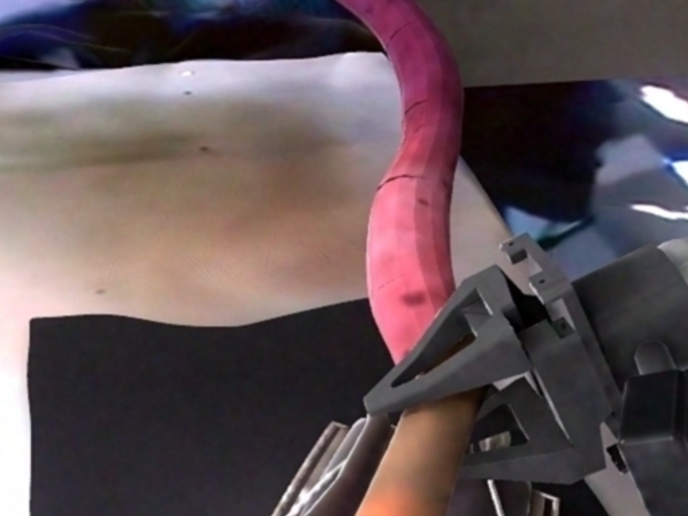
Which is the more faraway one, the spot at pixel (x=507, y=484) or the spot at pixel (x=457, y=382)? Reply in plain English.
Depth comparison of the spot at pixel (x=507, y=484) and the spot at pixel (x=457, y=382): the farther is the spot at pixel (x=507, y=484).

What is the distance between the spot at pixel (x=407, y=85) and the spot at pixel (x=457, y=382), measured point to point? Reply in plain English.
A straight line from the spot at pixel (x=407, y=85) to the spot at pixel (x=457, y=382) would be 348 millimeters long.

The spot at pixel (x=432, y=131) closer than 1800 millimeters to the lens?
Yes

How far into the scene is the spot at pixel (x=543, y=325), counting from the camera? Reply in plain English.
From where the picture was taken, the spot at pixel (x=543, y=325) is about 454 millimeters away.

